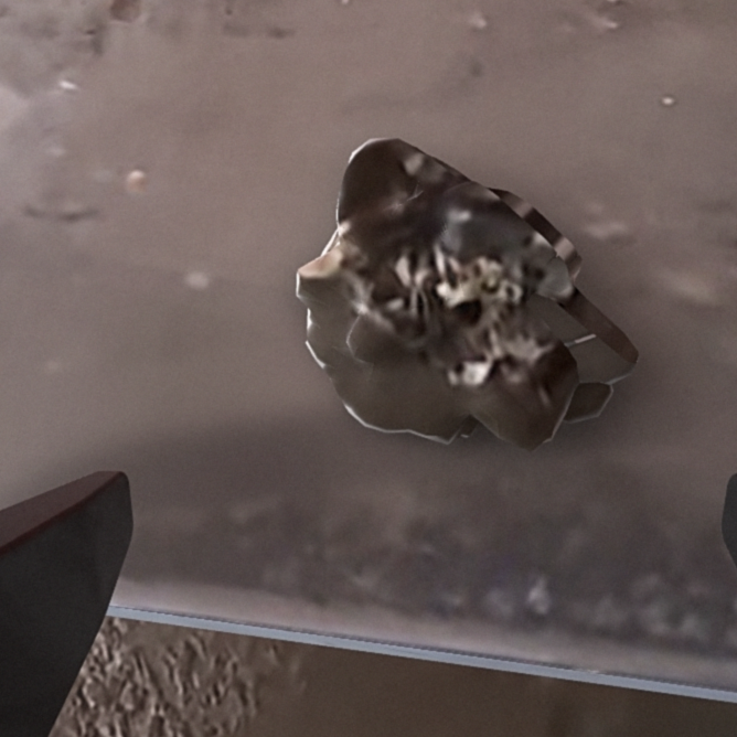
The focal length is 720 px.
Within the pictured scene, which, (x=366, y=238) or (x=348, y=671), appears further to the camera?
(x=348, y=671)

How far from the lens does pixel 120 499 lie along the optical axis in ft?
0.334

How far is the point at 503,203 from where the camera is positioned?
212 mm

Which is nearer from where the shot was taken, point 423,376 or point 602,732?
point 423,376

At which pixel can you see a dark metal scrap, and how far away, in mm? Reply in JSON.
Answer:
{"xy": [448, 344], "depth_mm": 226}

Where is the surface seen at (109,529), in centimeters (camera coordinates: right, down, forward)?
(-3.5, 2.2, 9.8)

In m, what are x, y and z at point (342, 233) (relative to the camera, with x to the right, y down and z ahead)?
(-0.008, -0.044, 0.233)

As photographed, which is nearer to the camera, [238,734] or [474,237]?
[474,237]

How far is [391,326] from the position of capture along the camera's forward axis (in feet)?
0.734

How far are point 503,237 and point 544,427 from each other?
0.189 feet

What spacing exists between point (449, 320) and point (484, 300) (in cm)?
1.2

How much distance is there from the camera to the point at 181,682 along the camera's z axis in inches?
15.60

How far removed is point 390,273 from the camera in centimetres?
22.5

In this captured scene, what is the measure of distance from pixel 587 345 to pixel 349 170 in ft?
0.312

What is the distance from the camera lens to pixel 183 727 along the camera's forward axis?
39.0 cm

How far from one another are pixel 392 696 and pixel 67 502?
34.7 centimetres

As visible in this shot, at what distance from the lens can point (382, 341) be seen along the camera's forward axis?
0.225m

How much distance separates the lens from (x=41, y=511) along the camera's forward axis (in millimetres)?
86
